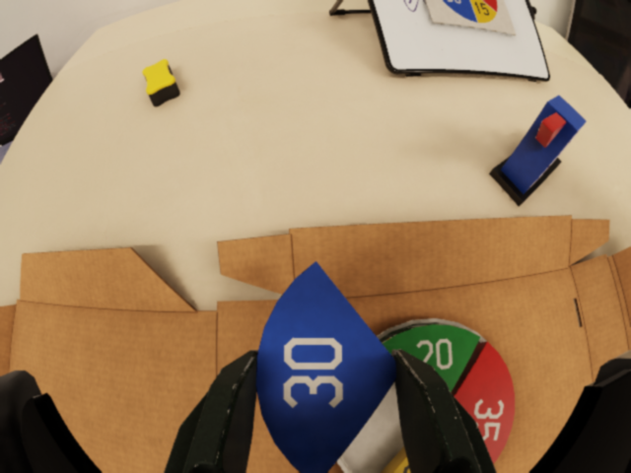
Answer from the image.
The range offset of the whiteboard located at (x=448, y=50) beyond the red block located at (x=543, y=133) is 13.3 cm.
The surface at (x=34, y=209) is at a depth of 21.7 cm.
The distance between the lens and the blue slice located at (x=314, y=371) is 9.5 cm.
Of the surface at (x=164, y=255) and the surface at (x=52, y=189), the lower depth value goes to the surface at (x=164, y=255).
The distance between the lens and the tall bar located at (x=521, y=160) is 19.2 cm.
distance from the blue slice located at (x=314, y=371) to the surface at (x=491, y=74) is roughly 38.8 cm
